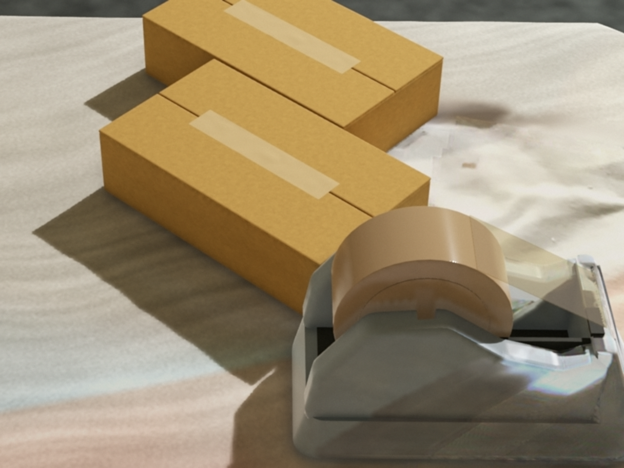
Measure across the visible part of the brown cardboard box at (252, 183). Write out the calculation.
Actual size ≈ 12.9 cm
Edge pixels: (207, 255), (302, 106)
Size in pixels = √((302 − 207)² + (255 − 106)²) = 177 px
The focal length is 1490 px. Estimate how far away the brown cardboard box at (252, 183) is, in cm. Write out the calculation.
Depth = focal length × actual size / size in pixels = 1490 × 12.9 / 177 = 108.6 cm
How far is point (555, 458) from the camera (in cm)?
89.6
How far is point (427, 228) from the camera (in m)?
0.847
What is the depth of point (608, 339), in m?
0.862
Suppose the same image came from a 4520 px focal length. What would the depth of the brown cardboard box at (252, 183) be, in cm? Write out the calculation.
Depth = focal length × actual size / size in pixels = 4520 × 12.9 / 177 = 329.4 cm
